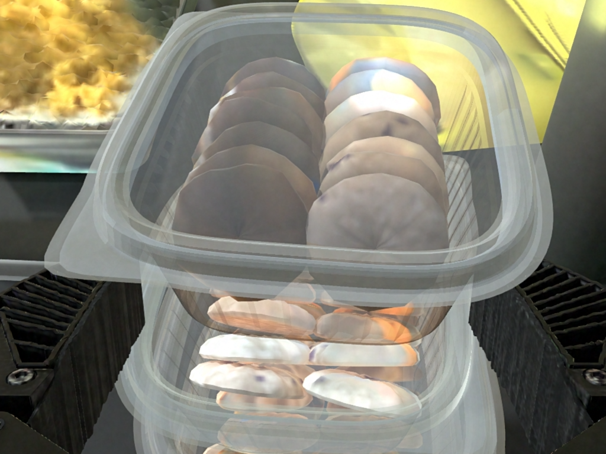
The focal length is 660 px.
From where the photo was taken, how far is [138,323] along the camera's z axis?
0.609 ft

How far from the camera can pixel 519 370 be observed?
152 millimetres

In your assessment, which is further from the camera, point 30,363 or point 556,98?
point 556,98

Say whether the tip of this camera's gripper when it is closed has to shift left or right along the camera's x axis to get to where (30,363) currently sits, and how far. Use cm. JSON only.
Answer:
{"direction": "left", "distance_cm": 5.4}

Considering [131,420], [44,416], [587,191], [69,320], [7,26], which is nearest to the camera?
[44,416]

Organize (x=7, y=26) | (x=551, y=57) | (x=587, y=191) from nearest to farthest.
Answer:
(x=587, y=191) → (x=551, y=57) → (x=7, y=26)

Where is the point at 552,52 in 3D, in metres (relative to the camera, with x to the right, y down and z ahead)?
(0.205, -0.143, 0.539)

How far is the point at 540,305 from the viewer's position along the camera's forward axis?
0.150 meters

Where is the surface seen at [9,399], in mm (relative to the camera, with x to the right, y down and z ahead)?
(-53, 31, 119)

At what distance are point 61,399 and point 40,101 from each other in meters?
0.456

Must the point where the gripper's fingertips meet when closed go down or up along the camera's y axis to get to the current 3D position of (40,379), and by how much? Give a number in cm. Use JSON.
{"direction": "down", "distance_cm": 1.8}

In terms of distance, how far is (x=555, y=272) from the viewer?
0.169 m

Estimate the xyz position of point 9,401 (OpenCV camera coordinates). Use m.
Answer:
(-0.053, 0.032, 0.119)

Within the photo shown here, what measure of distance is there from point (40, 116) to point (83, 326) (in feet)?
1.386

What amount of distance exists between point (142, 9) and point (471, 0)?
0.325 metres

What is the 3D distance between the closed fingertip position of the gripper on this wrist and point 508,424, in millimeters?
206

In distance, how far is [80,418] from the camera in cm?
14.1

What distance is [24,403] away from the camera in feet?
0.391

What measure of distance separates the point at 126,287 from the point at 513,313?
0.322 ft

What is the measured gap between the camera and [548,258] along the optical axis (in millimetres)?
428

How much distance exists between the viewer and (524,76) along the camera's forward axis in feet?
1.673

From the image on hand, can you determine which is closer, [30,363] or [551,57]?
[30,363]

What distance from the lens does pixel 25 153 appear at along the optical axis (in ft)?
1.624

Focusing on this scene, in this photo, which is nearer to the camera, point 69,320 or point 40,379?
point 40,379

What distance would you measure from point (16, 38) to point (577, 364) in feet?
2.032

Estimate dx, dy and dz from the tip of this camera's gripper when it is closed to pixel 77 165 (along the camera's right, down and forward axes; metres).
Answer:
(-0.174, -0.058, 0.301)

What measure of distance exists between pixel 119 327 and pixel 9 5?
600 millimetres
